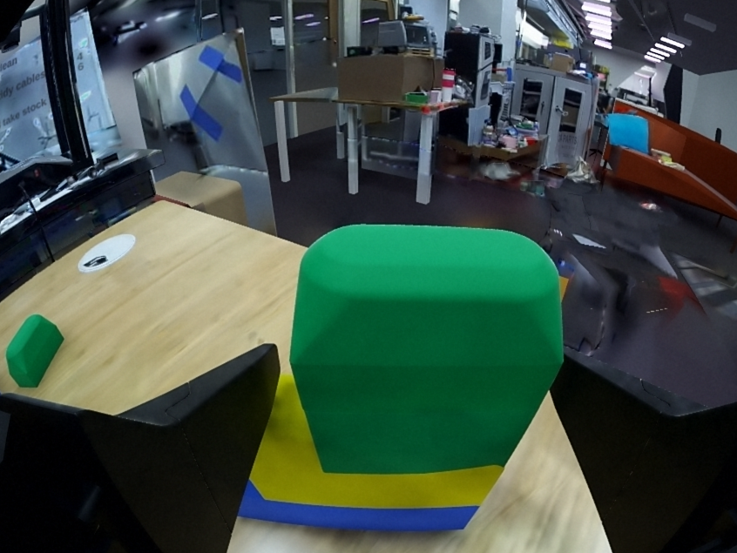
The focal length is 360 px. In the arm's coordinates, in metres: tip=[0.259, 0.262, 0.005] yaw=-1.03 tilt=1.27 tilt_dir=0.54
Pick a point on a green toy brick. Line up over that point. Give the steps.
Green toy brick: pixel (36, 342)
Going straight down, the gripper lands at: (413, 385)
Gap right in the image ≈ -0.329 m
Gap up in the image ≈ 0.076 m
Image right, in the arm's axes = (cos(yaw), sin(yaw)) = (cos(-1.03), sin(-1.03)) = (0.515, -0.857)
Image up, in the arm's axes = (-sin(yaw), cos(yaw)) = (0.857, 0.515)
Move = gap right × image right + gap up × image up = -0.329 × (0.515, -0.857) + 0.076 × (0.857, 0.515) = (-0.104, 0.321) m
Target = tip + move = (0.259, 0.262) + (-0.104, 0.321) = (0.155, 0.583) m
Distance to move = √((-0.104)² + 0.321²) = 0.337 m
Lined up before the move (within 0.02 m)? 0.337 ≥ 0.02, so no
